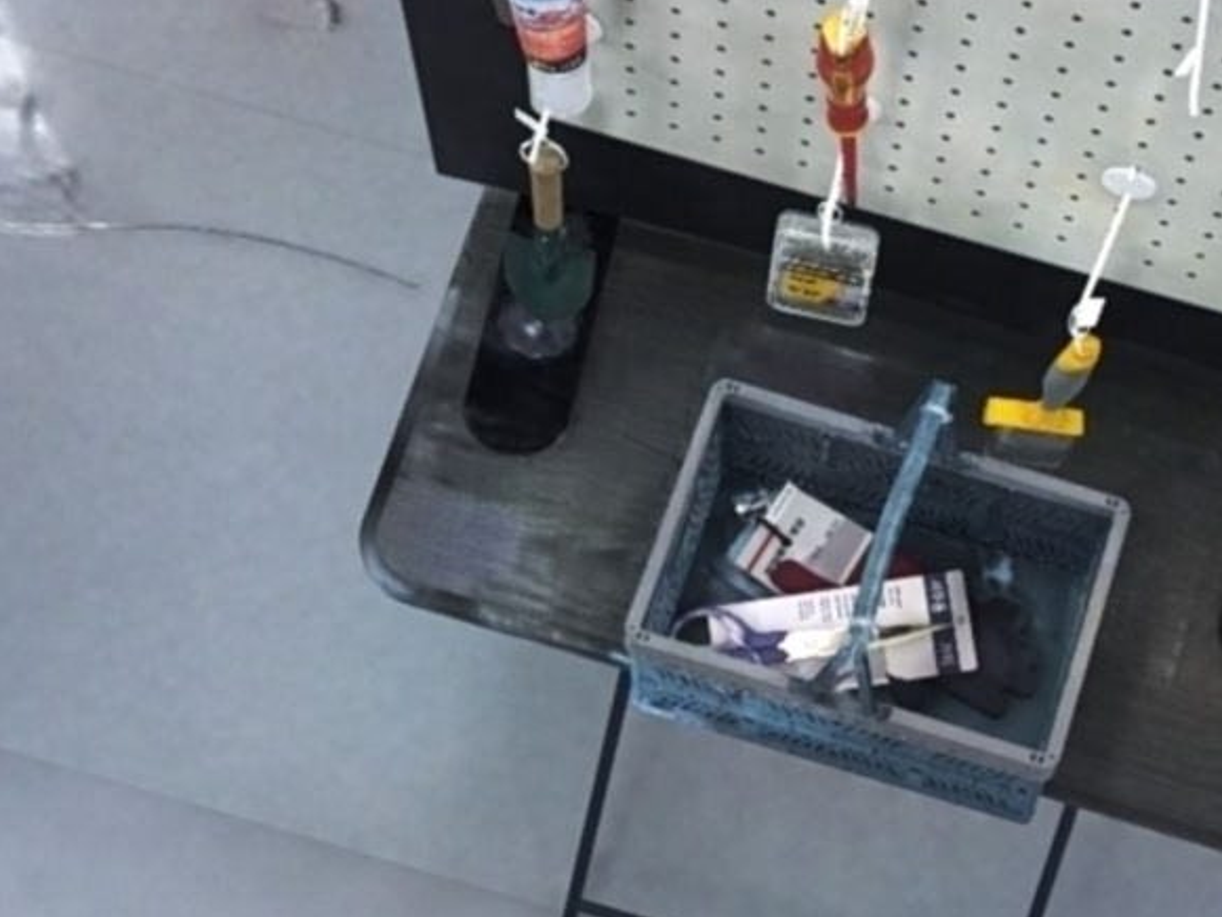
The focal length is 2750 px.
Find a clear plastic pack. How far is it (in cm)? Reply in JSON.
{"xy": [850, 266], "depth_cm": 172.2}
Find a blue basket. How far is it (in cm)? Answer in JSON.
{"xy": [873, 747], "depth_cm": 187.4}
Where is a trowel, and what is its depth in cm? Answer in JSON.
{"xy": [547, 295], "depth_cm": 184.2}
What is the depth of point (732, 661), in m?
1.802
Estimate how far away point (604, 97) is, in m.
1.768
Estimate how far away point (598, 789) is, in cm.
247.1
